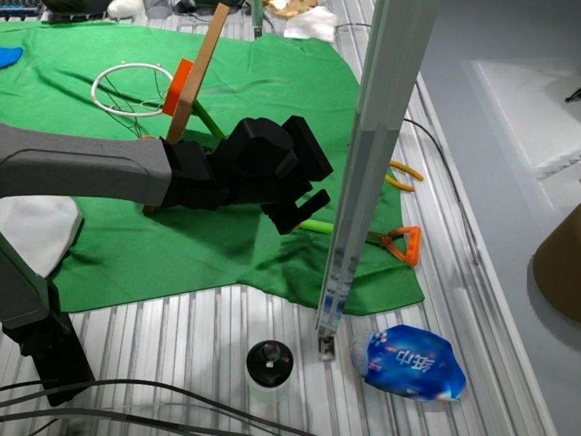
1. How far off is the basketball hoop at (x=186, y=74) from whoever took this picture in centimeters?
approximately 69.5 cm
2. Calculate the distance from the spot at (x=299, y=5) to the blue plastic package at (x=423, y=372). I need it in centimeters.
approximately 105.2 cm
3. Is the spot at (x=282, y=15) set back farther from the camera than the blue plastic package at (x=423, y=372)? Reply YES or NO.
YES
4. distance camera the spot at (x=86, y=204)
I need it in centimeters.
approximately 86.6 cm
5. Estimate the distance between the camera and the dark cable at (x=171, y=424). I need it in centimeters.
approximately 60.8 cm
